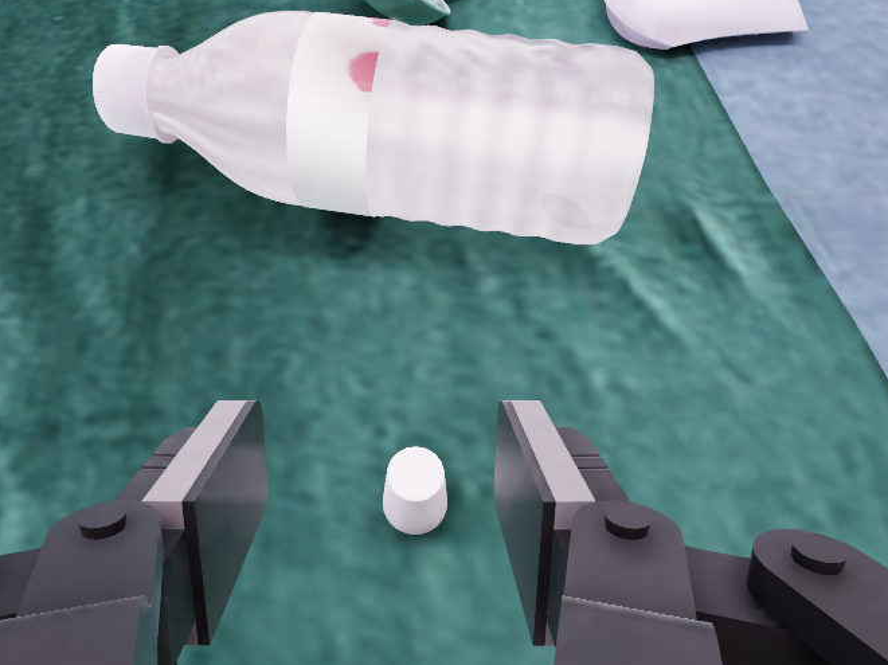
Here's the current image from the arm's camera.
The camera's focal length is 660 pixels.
> 10 centimeters wide hole, the clear plastic bottle at x=366, y=151 pass or not
True or false?
True.
> Of the white stopper at x=414, y=491 and the clear plastic bottle at x=366, y=151, which one is farther from the camera? Answer in a sentence.
The farther one is the clear plastic bottle.
> gripper aperture needed for the white stopper at x=414, y=491? Tell me briefly.
Something like 2 centimeters.
> What's the biggest dimension of the clear plastic bottle at x=366, y=151? Answer in a sentence.
It measures roughly 17 centimeters.
> If you measured straight from the white stopper at x=414, y=491 to the clear plastic bottle at x=366, y=151 with a ruler, what would you get? Tell me briefly.
Around 11 centimeters, point to point.
